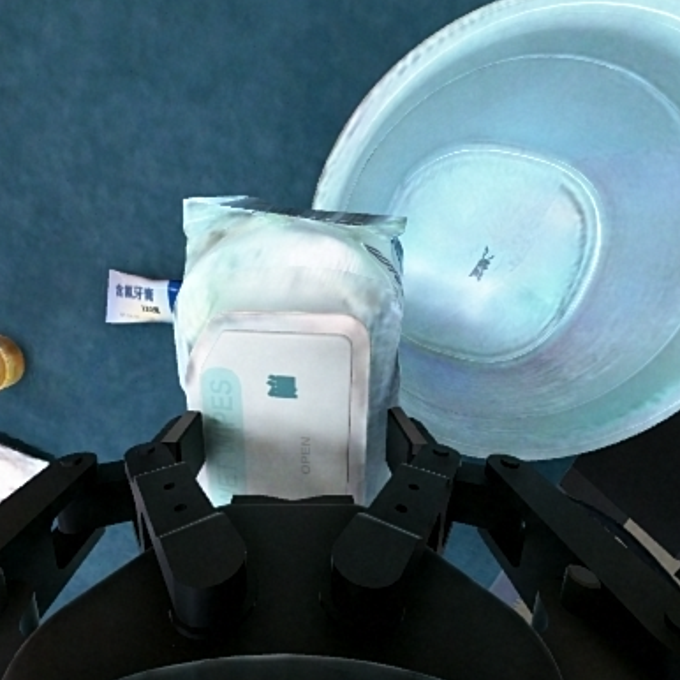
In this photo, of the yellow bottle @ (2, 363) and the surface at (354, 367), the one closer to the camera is the surface at (354, 367).
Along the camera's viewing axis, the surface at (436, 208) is 291 millimeters out.
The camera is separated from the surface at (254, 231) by 155 millimeters.
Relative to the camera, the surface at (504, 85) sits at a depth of 234 millimeters.
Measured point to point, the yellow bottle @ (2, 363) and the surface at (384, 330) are 420 millimeters apart.
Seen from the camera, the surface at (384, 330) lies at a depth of 135 millimeters.
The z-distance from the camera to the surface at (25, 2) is 280 millimeters.
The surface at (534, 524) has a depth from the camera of 82 millimeters.
